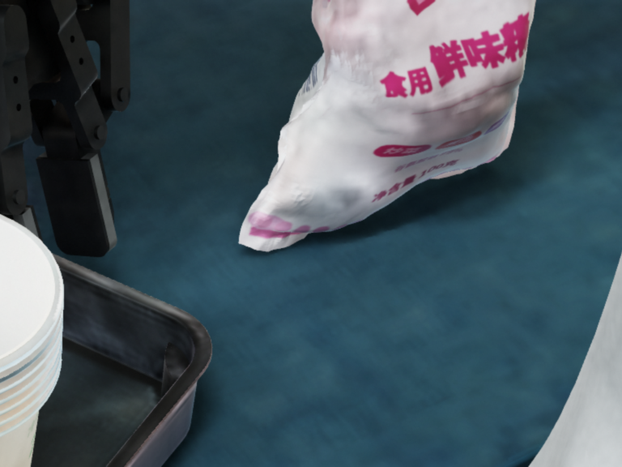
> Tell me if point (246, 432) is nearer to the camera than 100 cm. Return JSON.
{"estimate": true}
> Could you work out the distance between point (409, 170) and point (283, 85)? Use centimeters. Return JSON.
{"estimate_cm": 10.7}
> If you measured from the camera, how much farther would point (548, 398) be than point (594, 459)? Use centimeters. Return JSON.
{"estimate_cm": 15.7}
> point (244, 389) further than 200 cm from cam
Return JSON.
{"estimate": false}
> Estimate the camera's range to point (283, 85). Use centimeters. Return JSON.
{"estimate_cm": 83.7}
